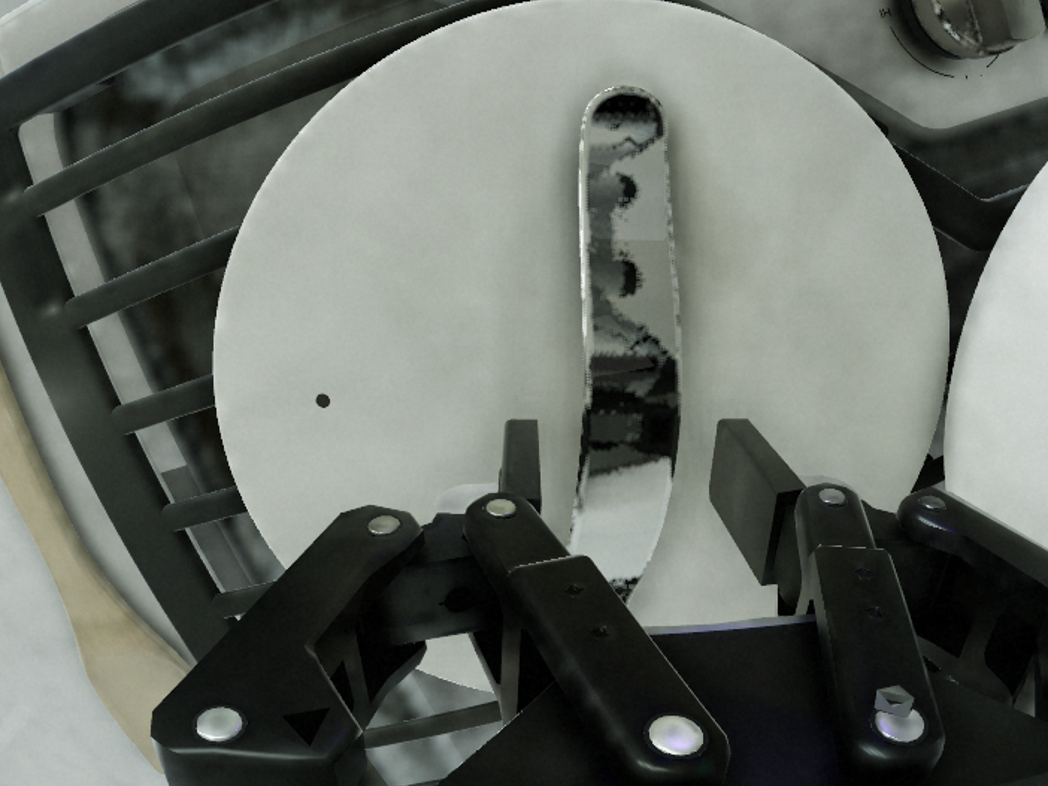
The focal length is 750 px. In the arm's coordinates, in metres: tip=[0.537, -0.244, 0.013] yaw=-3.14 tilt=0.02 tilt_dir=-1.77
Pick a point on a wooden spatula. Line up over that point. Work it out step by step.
Wooden spatula: pixel (93, 604)
Spot straight below the gripper: (615, 420)
Offset right in the image ≈ -0.196 m
Offset up in the image ≈ -0.121 m
Image right, in the arm's axes = (cos(yaw), sin(yaw)) = (cos(-3.14), sin(-3.14)) = (-1.000, -0.002)
Image up, in the arm's axes = (-sin(yaw), cos(yaw)) = (0.002, -1.000)
Move = offset right × image right + offset up × image up = -0.196 × (-1.000, -0.002) + (-0.121) × (0.002, -1.000) = (0.196, 0.121) m
Target = tip + move = (0.537, -0.244) + (0.196, 0.121) = (0.733, -0.123) m
Distance to move = √(0.196² + 0.121²) = 0.230 m
Lined up already (within 0.02 m)? 0.230 ≥ 0.02, so no
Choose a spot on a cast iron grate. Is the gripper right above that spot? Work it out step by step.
Cast iron grate: pixel (105, 426)
Spot straight below the gripper: (615, 420)
Offset right in the image ≈ -0.148 m
Offset up in the image ≈ -0.017 m
Image right, in the arm's axes = (cos(yaw), sin(yaw)) = (cos(-3.14), sin(-3.14)) = (-1.000, -0.002)
Image up, in the arm's axes = (-sin(yaw), cos(yaw)) = (0.002, -1.000)
Move = offset right × image right + offset up × image up = -0.148 × (-1.000, -0.002) + (-0.017) × (0.002, -1.000) = (0.148, 0.017) m
Target = tip + move = (0.537, -0.244) + (0.148, 0.017) = (0.685, -0.227) m
Distance to move = √(0.148² + 0.017²) = 0.149 m
Lined up (within 0.02 m)? 0.149 ≥ 0.02, so no
